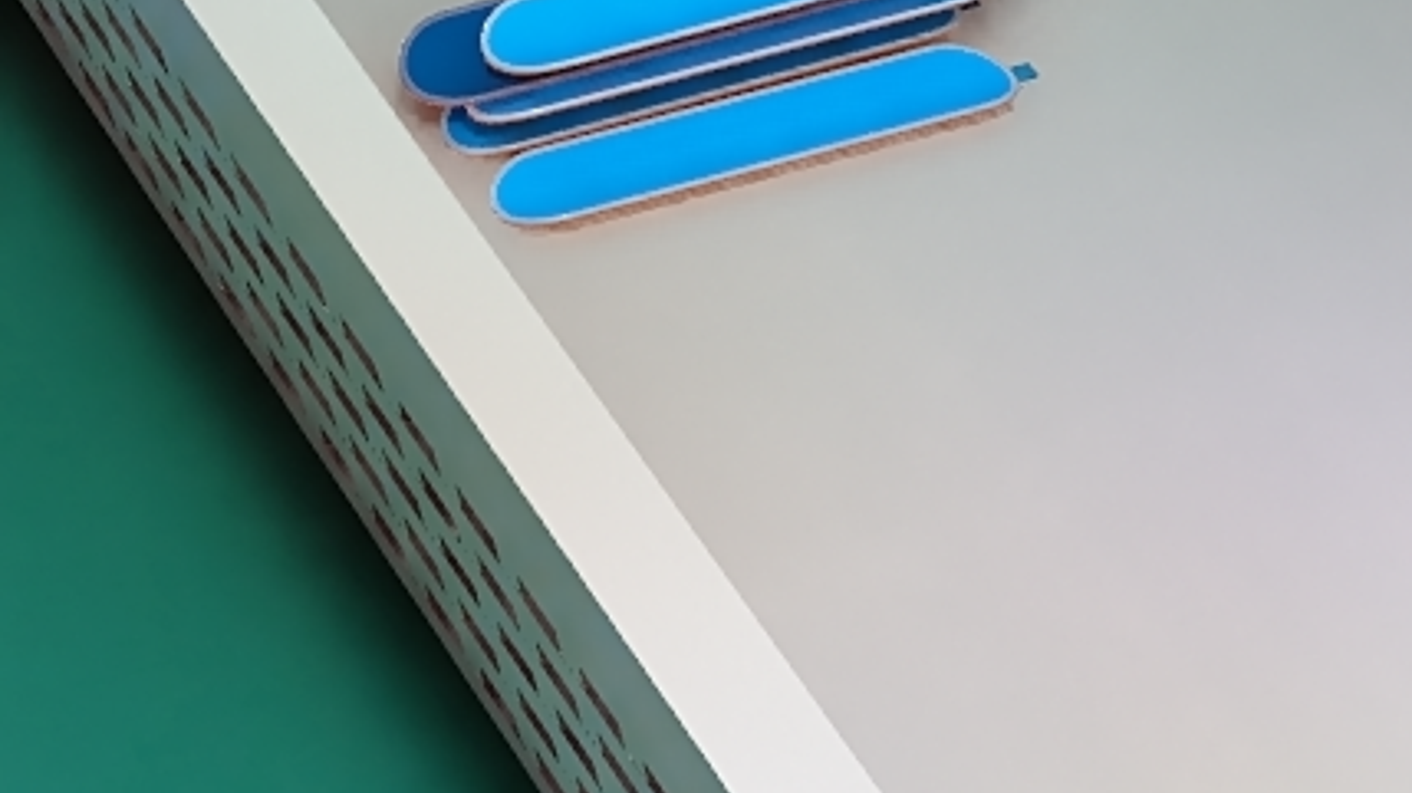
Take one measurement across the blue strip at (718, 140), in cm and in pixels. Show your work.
True size: about 6.1 cm
Endpoints: (490, 200), (1006, 66)
Apparent size = sqrt((1006 - 490)^2 + (200 - 66)^2) = 533 px
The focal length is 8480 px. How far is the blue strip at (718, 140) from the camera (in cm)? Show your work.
Distance from the camera = focal length * true size / apparent size = 8480 * 6.1 / 533 = 97.1 cm
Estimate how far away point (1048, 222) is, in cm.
92.7
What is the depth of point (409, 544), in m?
0.864
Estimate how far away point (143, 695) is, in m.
0.864
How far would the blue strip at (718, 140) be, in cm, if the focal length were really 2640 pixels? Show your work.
Distance from the camera = focal length * true size / apparent size = 2640 * 6.1 / 533 = 30.2 cm
